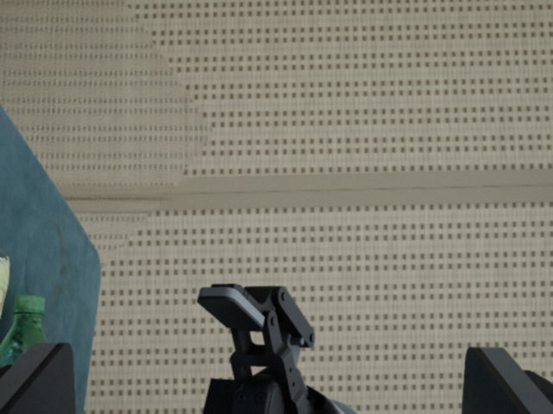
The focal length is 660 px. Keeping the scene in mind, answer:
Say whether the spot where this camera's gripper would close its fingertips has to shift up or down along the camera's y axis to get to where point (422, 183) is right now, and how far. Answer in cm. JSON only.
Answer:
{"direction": "up", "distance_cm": 8.7}

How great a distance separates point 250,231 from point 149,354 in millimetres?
331

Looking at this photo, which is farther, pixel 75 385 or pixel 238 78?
pixel 238 78

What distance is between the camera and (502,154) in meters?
1.37

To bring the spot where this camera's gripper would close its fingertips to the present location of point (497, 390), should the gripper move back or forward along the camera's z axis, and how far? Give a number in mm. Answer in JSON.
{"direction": "back", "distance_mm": 28}

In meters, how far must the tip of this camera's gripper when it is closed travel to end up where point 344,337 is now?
1.25

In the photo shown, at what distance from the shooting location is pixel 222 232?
1.38m

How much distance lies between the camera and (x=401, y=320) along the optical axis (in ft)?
4.47

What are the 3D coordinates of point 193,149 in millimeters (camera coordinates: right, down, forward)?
(-175, -122, 1392)

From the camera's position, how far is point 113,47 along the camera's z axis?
4.694ft

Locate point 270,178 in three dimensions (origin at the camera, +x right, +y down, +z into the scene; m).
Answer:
(-0.014, -0.060, 1.375)

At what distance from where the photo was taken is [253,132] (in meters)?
1.40

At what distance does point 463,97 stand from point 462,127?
6.4 cm

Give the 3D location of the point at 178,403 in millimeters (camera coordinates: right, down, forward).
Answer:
(-203, 408, 1365)

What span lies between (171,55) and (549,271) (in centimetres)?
91.7

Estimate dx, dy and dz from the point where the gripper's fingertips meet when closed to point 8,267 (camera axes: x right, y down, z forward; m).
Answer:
(-0.283, 0.027, 0.549)

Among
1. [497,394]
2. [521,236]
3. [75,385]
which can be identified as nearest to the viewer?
[497,394]

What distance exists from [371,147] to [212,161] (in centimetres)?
33.4

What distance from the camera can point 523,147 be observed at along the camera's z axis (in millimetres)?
1376

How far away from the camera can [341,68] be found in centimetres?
141.1

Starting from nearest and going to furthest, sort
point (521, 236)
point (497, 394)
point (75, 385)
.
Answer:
point (497, 394) < point (75, 385) < point (521, 236)

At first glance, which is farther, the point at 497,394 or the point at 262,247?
the point at 262,247

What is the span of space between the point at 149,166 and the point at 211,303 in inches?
42.81

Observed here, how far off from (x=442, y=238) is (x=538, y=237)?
197mm

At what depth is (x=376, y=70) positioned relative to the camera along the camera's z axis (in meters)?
1.41

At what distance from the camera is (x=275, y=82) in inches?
55.51
